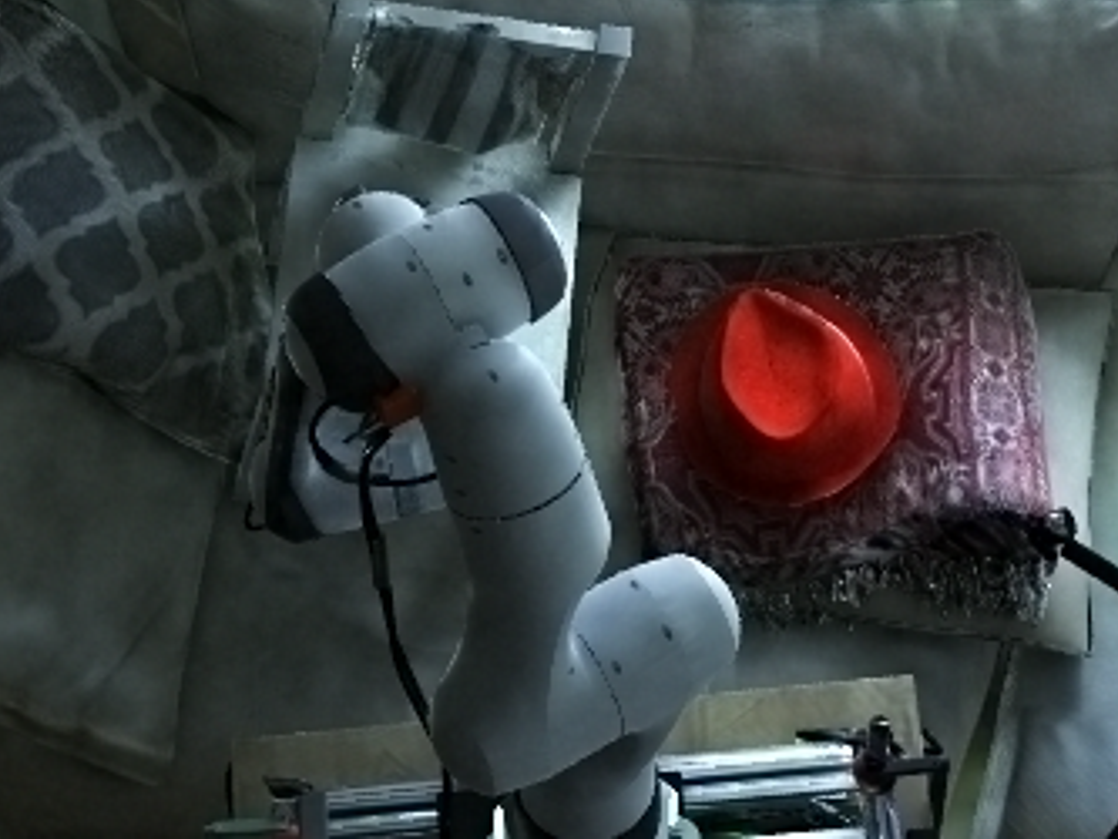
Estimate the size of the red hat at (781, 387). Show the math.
True size ~ 20.8 cm
Edges: (753, 285), (812, 500)
Apparent size = sqrt((812 - 753)**2 + (500 - 285)**2) = 223 px
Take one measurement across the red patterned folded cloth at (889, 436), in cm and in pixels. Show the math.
True size ~ 39.5 cm
Edges: (624, 456), (1043, 426)
Apparent size = sqrt((1043 - 624)**2 + (456 - 426)**2) = 420 px
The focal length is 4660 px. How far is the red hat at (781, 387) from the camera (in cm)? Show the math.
Depth = focal length * true size / apparent size = 4660 * 20.8 / 223 = 434.7 cm
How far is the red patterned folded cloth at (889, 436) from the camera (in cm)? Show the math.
Depth = focal length * true size / apparent size = 4660 * 39.5 / 420 = 438.3 cm
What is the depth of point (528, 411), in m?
3.42
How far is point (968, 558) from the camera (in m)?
4.33
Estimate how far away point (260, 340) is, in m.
4.42
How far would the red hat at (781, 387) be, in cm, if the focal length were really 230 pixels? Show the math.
Depth = focal length * true size / apparent size = 230 * 20.8 / 223 = 21.5 cm
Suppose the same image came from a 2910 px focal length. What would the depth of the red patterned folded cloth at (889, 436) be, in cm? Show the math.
Depth = focal length * true size / apparent size = 2910 * 39.5 / 420 = 273.7 cm
